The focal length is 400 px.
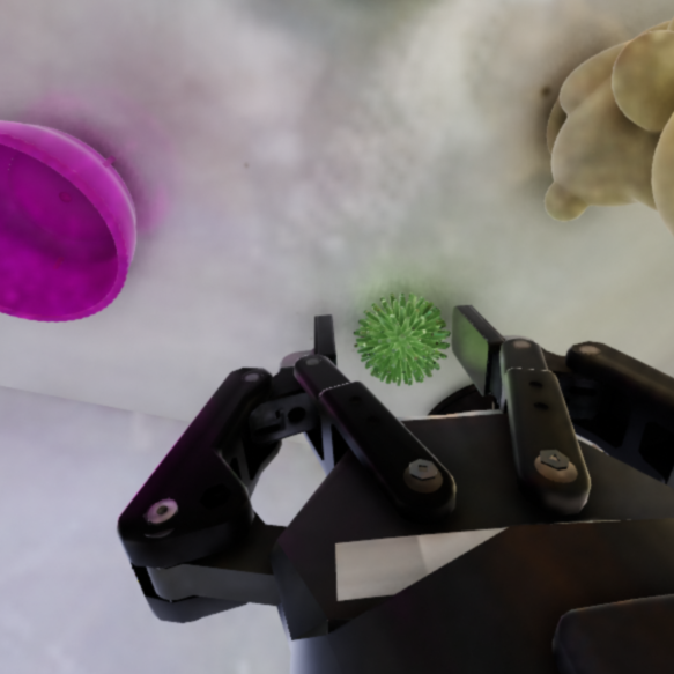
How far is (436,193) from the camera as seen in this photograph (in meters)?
0.150

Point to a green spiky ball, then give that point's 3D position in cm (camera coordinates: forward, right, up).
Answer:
(410, 350), at (15.5, 2.9, -0.5)

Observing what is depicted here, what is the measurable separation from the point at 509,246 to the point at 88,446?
21.3 cm

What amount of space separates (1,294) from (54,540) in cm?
9.9

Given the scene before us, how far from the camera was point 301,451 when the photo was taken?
0.790ft

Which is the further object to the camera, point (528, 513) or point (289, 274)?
point (289, 274)

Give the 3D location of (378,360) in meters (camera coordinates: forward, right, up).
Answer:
(0.157, 0.016, -0.009)

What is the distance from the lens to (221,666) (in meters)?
0.155

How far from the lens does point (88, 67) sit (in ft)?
0.388

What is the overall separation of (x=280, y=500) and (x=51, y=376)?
0.128 metres

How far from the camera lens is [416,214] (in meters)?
0.155

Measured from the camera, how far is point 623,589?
36 mm

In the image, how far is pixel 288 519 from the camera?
207 millimetres

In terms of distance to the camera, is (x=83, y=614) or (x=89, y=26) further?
(x=83, y=614)

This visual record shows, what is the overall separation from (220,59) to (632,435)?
0.159 metres

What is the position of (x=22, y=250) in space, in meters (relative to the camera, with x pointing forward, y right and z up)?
(0.143, -0.112, 0.031)

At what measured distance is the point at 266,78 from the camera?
123 millimetres

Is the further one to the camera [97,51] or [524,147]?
[524,147]
